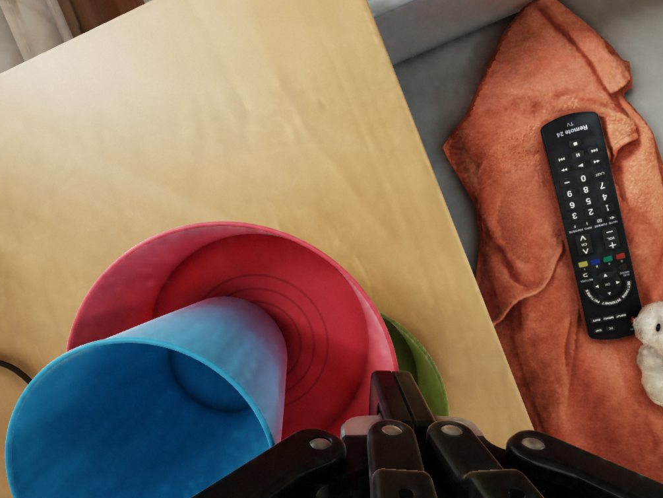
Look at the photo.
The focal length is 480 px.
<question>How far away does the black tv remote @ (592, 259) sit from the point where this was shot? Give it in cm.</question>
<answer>44.8 cm</answer>
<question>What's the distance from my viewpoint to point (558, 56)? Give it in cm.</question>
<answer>43.5 cm</answer>
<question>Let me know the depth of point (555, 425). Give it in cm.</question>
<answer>47.5 cm</answer>
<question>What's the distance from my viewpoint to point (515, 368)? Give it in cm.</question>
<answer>47.6 cm</answer>
